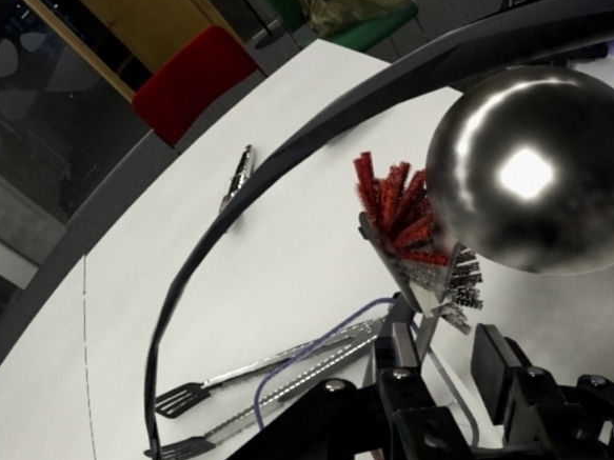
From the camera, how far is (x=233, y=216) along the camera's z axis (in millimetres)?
81

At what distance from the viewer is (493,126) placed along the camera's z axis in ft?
0.409

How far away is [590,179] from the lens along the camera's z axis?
10.8cm

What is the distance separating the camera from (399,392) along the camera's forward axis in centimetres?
10.7

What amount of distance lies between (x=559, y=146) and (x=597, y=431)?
0.083 m

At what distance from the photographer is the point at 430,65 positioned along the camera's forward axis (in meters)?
0.037

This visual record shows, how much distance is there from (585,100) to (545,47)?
113 mm

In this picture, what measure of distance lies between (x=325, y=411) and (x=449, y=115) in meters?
0.105

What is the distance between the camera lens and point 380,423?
111 mm

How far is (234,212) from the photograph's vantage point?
0.080 meters

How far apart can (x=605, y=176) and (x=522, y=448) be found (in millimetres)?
78

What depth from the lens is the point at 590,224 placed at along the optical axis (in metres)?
0.109

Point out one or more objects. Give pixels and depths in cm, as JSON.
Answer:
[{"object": "green chair", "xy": [353, 0], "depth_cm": 154.1}, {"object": "silver ladle", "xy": [593, 182], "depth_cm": 10.7}, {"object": "red chair", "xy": [199, 61], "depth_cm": 167.5}]

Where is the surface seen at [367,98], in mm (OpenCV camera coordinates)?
(6, -14, 45)

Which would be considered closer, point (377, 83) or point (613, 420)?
point (377, 83)

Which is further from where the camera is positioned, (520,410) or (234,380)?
(234,380)

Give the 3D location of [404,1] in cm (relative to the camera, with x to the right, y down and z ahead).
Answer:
(31.9, -82.0, 143.7)

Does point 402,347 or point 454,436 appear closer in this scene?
point 454,436
